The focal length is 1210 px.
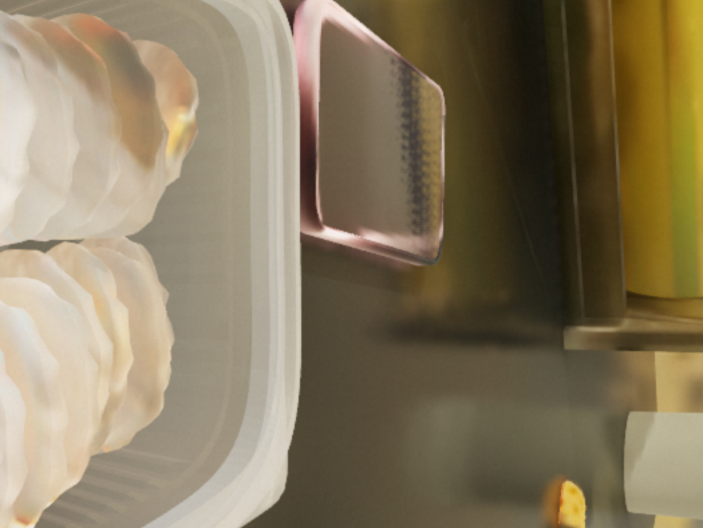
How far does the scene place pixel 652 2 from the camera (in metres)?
0.83

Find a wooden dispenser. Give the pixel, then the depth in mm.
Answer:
[595, 126], 840 mm

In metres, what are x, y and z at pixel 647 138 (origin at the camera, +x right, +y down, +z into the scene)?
(0.209, -0.088, 0.866)

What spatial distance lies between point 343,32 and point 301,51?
0.095 ft

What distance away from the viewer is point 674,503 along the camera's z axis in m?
1.19

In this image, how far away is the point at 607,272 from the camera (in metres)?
0.88

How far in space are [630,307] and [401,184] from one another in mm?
461

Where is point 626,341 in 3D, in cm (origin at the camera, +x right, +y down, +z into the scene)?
(19.3, 5.4, 86.4)

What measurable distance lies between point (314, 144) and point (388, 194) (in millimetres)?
80

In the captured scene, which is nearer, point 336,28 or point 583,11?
point 336,28

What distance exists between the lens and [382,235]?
461 millimetres

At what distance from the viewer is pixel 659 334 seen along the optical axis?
2.802 ft

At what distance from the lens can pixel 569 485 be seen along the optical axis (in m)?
0.87

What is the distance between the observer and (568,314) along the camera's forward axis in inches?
34.68

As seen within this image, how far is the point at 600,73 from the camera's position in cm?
82.5

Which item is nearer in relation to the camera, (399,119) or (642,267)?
(399,119)

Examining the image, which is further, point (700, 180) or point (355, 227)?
point (700, 180)
